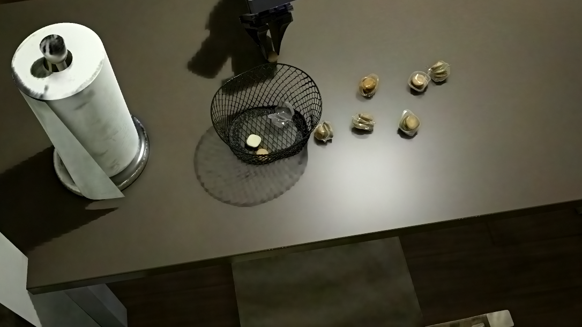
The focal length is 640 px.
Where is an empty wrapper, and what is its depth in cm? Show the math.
Pixel: (280, 113)
Edges: (275, 125), (290, 104)
Apparent size = √((290 − 275)² + (125 − 104)²) = 26 px
Actual size ≈ 5.0 cm
Depth = focal length × actual size ÷ apparent size = 640 × 5.0 ÷ 26 = 123.1 cm
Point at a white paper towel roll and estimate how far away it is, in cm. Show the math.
Pixel: (99, 127)
Edges: (47, 133), (120, 90)
Apparent size = √((120 − 47)² + (133 − 90)²) = 85 px
Actual size ≈ 13.3 cm
Depth = focal length × actual size ÷ apparent size = 640 × 13.3 ÷ 85 = 100.1 cm
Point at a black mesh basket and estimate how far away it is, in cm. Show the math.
Pixel: (271, 156)
Edges: (252, 68), (282, 158)
Apparent size = √((282 − 252)² + (158 − 68)²) = 95 px
Actual size ≈ 17.5 cm
Depth = focal length × actual size ÷ apparent size = 640 × 17.5 ÷ 95 = 117.9 cm
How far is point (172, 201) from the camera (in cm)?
114.3
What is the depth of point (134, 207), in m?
1.140
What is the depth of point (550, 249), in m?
1.962
